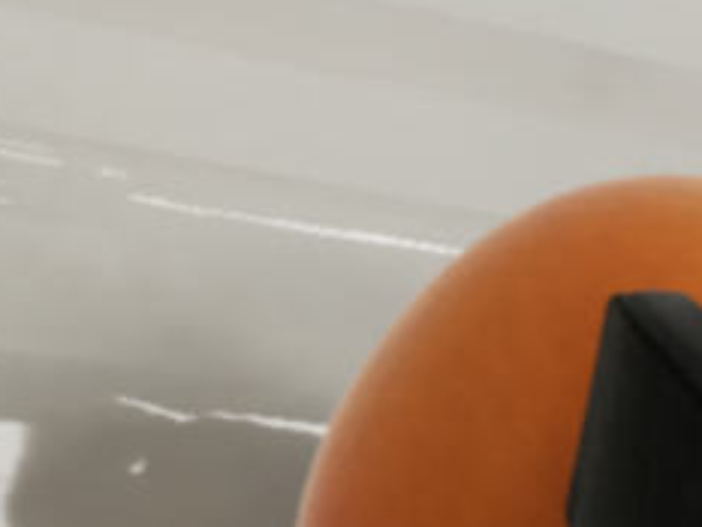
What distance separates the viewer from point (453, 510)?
0.477ft

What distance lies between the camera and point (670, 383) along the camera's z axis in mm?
109

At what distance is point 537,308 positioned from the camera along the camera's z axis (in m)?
0.150

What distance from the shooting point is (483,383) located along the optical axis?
5.83 inches

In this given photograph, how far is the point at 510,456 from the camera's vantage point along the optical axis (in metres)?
0.143

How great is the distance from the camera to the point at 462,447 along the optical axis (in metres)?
0.147

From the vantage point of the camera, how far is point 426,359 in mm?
156

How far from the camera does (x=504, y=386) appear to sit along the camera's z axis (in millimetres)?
146
